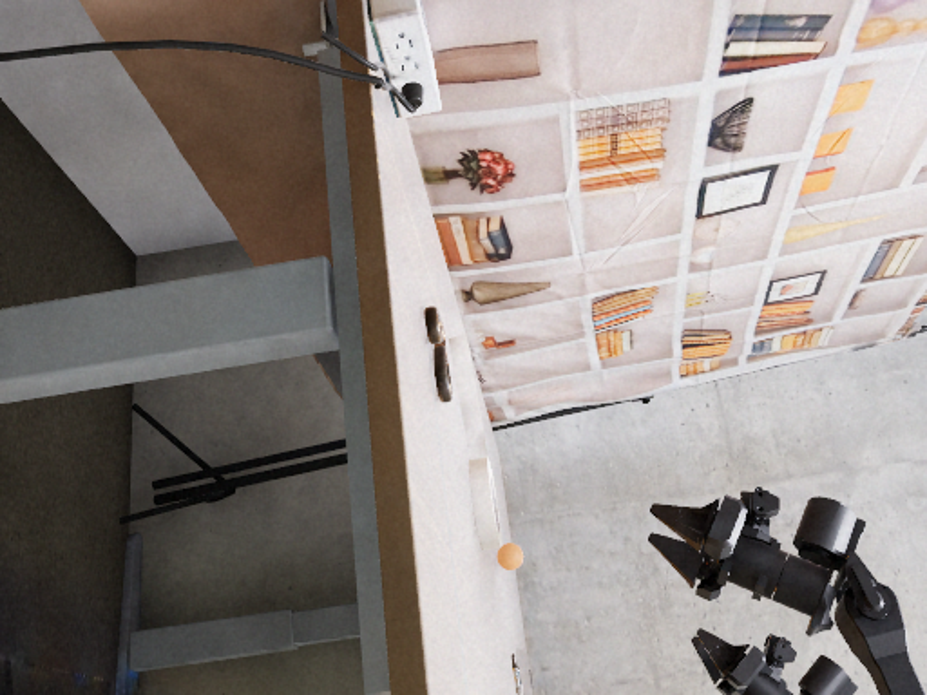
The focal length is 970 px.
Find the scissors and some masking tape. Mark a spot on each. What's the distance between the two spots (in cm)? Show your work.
Scissors: at (435, 339), depth ~ 92.3 cm
Masking tape: at (482, 480), depth ~ 119.8 cm
Gap in the image plane ~ 17.8 cm
Depth gap = 119.8 - 92.3 = 27.5 cm
Distance = sqrt(gap in the image plane**2 + depth gap**2) = sqrt(17.8**2 + 27.5**2) = 32.8 cm
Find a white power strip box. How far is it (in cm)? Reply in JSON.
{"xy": [402, 20], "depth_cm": 87.5}
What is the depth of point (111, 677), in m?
2.044
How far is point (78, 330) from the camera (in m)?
0.766
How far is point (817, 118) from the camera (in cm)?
116.4
